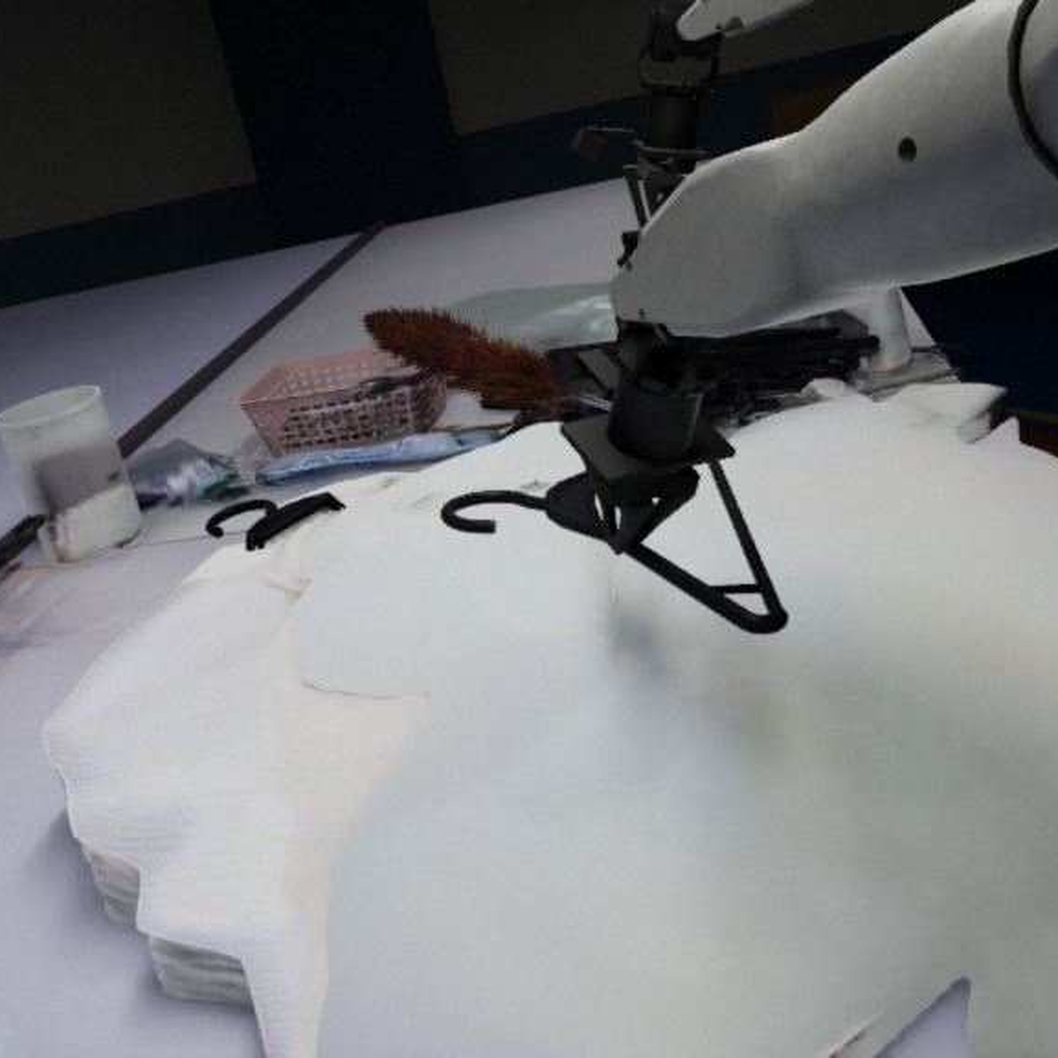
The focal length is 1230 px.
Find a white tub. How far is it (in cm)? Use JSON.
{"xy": [81, 483], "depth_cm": 166.1}
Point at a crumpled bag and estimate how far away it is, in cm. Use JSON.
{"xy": [186, 465], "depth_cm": 181.7}
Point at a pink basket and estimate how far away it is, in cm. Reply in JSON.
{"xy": [248, 399], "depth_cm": 192.4}
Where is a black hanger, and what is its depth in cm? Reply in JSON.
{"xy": [634, 551], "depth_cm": 88.5}
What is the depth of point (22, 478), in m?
1.67
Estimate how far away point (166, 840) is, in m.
0.89
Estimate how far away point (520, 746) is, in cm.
83.5
